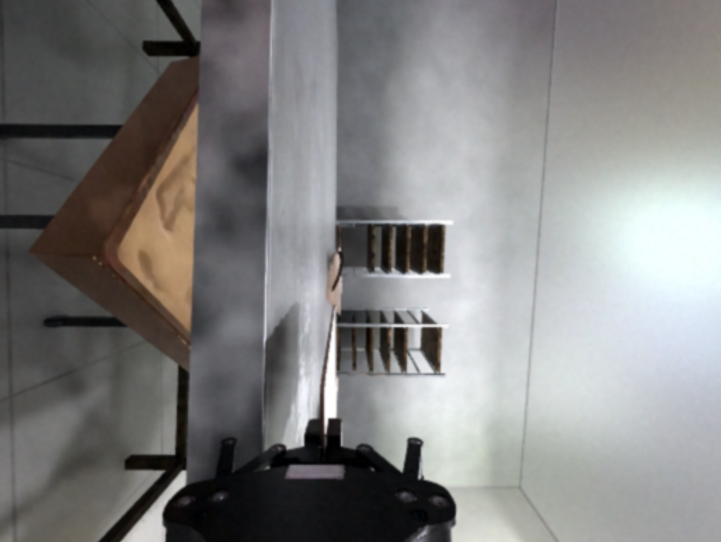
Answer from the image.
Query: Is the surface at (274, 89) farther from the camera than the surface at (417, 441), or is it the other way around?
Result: The surface at (274, 89).
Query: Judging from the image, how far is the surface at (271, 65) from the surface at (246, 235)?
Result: Approx. 10.2 cm.
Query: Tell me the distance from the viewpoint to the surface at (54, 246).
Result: Approx. 31.4 cm.
